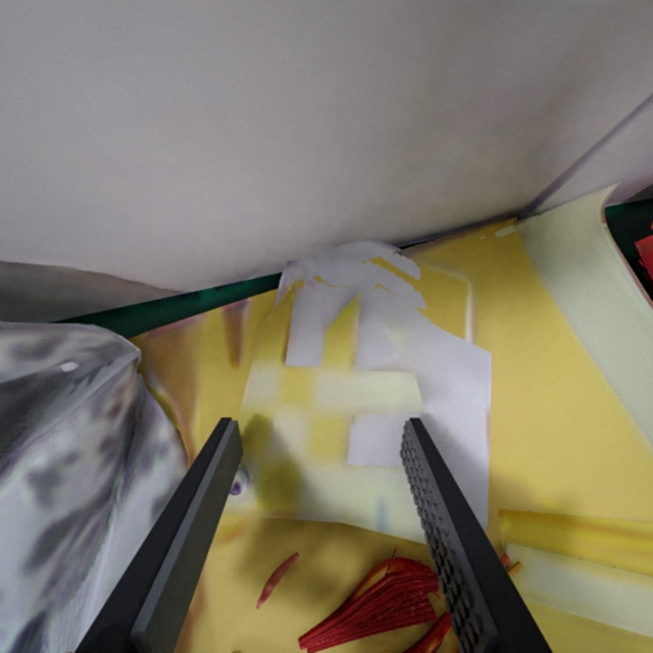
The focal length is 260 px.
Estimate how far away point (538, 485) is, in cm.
12.4
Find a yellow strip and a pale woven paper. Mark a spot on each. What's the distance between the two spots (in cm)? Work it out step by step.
Yellow strip: pixel (614, 541), depth ≈ 11.8 cm
Pale woven paper: pixel (311, 483), depth ≈ 12.0 cm
Offset in the image plane ≈ 14.1 cm
Depth offset = 12.0 - 11.8 = 0.2 cm
Total distance = √(offset in the image plane² + depth offset²) = √(14.1² + 0.2²) = 14.1 cm
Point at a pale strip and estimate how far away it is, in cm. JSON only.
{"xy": [605, 593], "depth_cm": 11.1}
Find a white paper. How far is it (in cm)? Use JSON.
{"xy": [381, 329], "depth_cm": 14.4}
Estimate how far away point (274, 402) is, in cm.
12.9
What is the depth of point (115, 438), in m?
0.110
